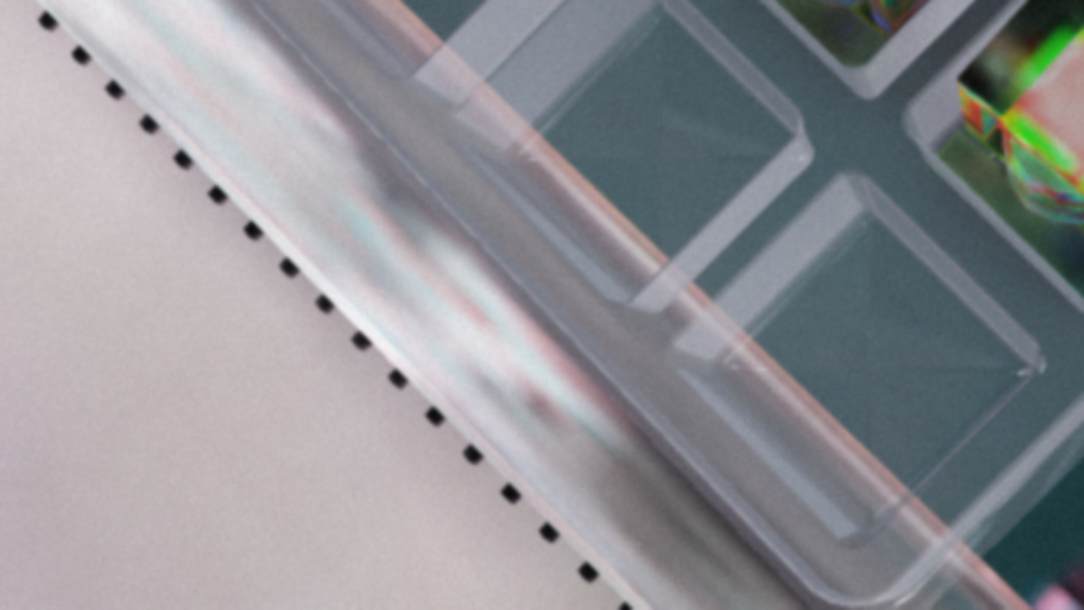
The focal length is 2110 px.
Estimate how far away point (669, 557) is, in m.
0.340
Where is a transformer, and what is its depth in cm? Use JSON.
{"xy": [1078, 93], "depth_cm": 28.3}
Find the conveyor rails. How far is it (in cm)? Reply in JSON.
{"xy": [639, 516], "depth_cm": 34.2}
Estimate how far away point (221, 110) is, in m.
0.363
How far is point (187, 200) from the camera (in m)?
0.443
